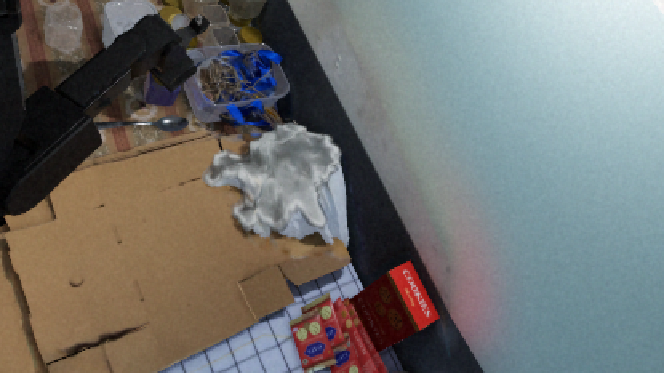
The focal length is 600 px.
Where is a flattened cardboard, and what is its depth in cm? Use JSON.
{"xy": [141, 258], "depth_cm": 108.6}
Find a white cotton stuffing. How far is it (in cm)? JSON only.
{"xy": [293, 186], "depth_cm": 121.3}
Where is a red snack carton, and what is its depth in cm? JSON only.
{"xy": [381, 301], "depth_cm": 116.5}
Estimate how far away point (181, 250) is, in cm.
113.0
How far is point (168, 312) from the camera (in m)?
1.06
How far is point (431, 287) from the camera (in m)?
1.14
